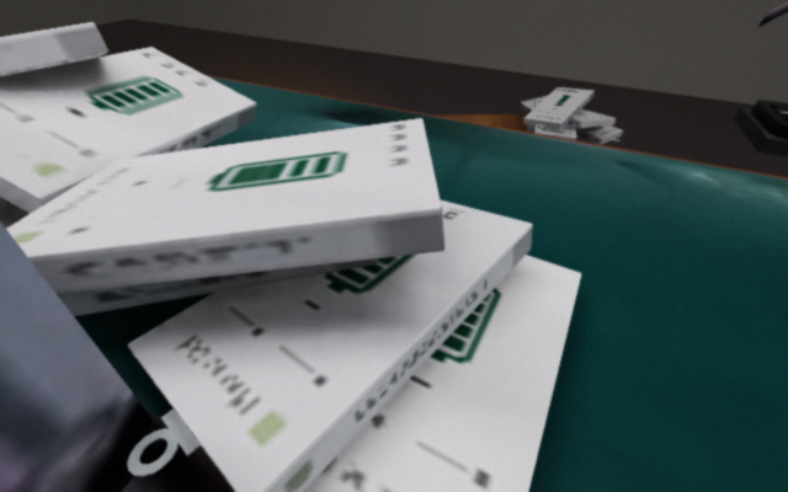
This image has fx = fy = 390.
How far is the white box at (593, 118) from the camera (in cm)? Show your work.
Physical span ≈ 8.4 cm
Edge pixels: (571, 118), (615, 118)
Span in the image = 615 - 571 = 44 px
Depth = focal length · physical span / span in the image = 390 · 8.4 / 44 = 74.5 cm
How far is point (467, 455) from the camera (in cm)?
10.9
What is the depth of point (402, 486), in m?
0.10
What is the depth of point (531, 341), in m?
0.14
